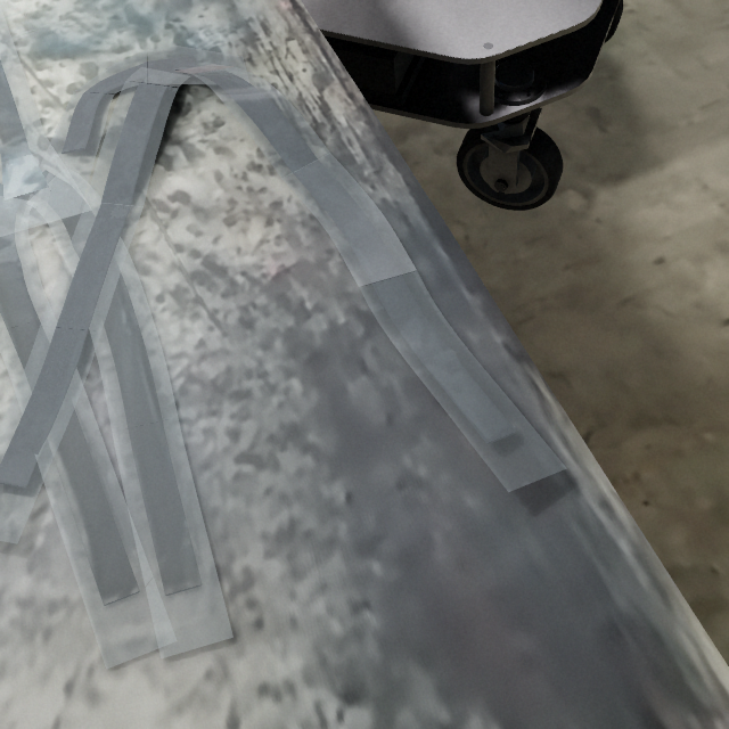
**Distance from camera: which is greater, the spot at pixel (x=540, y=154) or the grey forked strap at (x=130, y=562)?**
I'd go with the spot at pixel (x=540, y=154).

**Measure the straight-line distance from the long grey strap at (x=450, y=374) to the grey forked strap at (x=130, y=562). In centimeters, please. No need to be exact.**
Estimated: 27 centimeters.

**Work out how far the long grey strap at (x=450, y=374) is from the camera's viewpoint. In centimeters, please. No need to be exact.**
Maybe 104 centimeters.

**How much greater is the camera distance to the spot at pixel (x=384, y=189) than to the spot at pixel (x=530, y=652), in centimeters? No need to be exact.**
Approximately 25 centimeters.

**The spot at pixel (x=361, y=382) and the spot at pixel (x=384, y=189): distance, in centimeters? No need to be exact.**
About 20 centimeters.

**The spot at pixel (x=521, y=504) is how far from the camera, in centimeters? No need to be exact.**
Depth: 98 centimeters.

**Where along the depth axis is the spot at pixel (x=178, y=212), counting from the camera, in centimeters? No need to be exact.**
Roughly 116 centimeters from the viewpoint.

